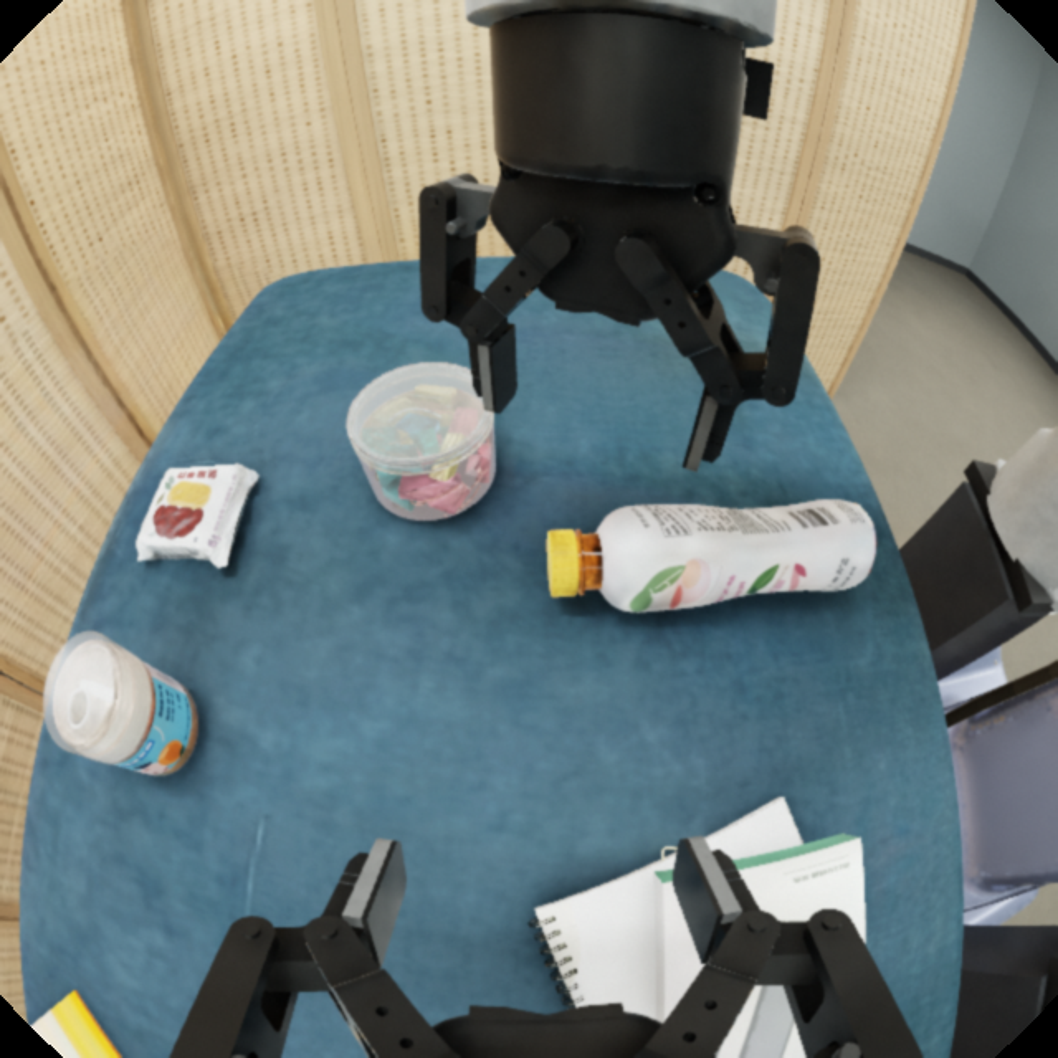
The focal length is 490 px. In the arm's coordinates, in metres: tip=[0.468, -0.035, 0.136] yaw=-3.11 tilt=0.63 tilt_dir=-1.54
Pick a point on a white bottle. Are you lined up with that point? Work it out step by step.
White bottle: at (686, 543)
Going straight down, the gripper lands at: (536, 839)
Offset right in the picture ≈ 0.085 m
Offset up in the picture ≈ 0.151 m
Picture right, in the arm's axes = (cos(yaw), sin(yaw)) = (cos(-3.11), sin(-3.11)) = (-1.000, -0.032)
Picture up, in the arm's axes = (-sin(yaw), cos(yaw)) = (0.032, -1.000)
Move = offset right × picture right + offset up × picture up = 0.085 × (-1.000, -0.032) + 0.151 × (0.032, -1.000) = (-0.080, -0.154) m
Goal = tip + move = (0.468, -0.035) + (-0.080, -0.154) = (0.388, -0.189) m
Distance to move = √((-0.080)² + (-0.154)²) = 0.174 m
Lined up (within 0.02 m)? 0.174 ≥ 0.02, so no
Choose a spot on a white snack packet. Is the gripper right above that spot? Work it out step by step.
White snack packet: at (185, 521)
Going straight down, the gripper lands at: (536, 839)
Offset right in the picture ≈ -0.269 m
Offset up in the picture ≈ 0.193 m
Picture right, in the arm's axes = (cos(yaw), sin(yaw)) = (cos(-3.11), sin(-3.11)) = (-1.000, -0.032)
Picture up, in the arm's axes = (-sin(yaw), cos(yaw)) = (0.032, -1.000)
Move = offset right × picture right + offset up × picture up = -0.269 × (-1.000, -0.032) + 0.193 × (0.032, -1.000) = (0.275, -0.184) m
Goal = tip + move = (0.468, -0.035) + (0.275, -0.184) = (0.743, -0.219) m
Distance to move = √(0.275² + (-0.184)²) = 0.331 m
Lined up (within 0.02 m)? 0.331 ≥ 0.02, so no
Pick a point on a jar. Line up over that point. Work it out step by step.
Jar: at (169, 701)
Going straight down, the gripper lands at: (536, 839)
Offset right in the picture ≈ -0.217 m
Offset up in the picture ≈ 0.052 m
Picture right, in the arm's axes = (cos(yaw), sin(yaw)) = (cos(-3.11), sin(-3.11)) = (-1.000, -0.032)
Picture up, in the arm's axes = (-sin(yaw), cos(yaw)) = (0.032, -1.000)
Move = offset right × picture right + offset up × picture up = -0.217 × (-1.000, -0.032) + 0.052 × (0.032, -1.000) = (0.219, -0.045) m
Goal = tip + move = (0.468, -0.035) + (0.219, -0.045) = (0.687, -0.080) m
Distance to move = √(0.219² + (-0.045)²) = 0.224 m
Lined up before the move (within 0.02 m)? 0.224 ≥ 0.02, so no
